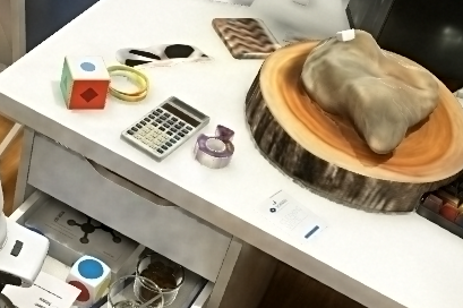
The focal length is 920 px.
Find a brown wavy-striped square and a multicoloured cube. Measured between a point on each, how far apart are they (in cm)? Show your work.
Brown wavy-striped square: pixel (249, 44), depth ≈ 152.0 cm
Multicoloured cube: pixel (89, 91), depth ≈ 129.1 cm
Offset in the image plane ≈ 25.9 cm
Depth offset = 152.0 - 129.1 = 22.9 cm
Total distance = √(offset in the image plane² + depth offset²) = √(25.9² + 22.9²) = 34.6 cm
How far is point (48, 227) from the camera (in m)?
1.417
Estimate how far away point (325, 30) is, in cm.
163.7
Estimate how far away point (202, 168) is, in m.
1.276
